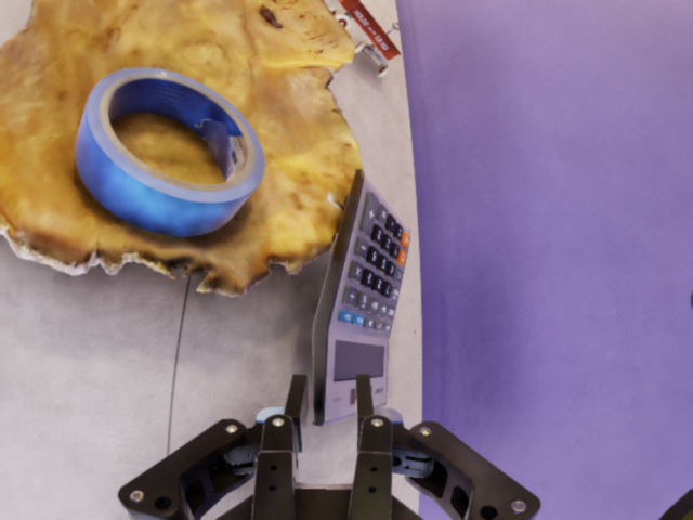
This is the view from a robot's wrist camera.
the surface at [384, 499] range from camera: 86 millimetres
the calculator at [365, 330] depth: 226 millimetres
range the surface at [479, 229] to the surface at [384, 499]: 310 millimetres
spatial distance the blue tape roll at [191, 202] to the red toy wagon at [343, 14]: 317 millimetres
less depth (the red toy wagon at [343, 14] vs the surface at [155, 407]): the surface at [155, 407]
range offset the blue tape roll at [191, 202] behind the surface at [144, 494]: 45 millimetres
the surface at [479, 229] depth from viewpoint: 350 millimetres
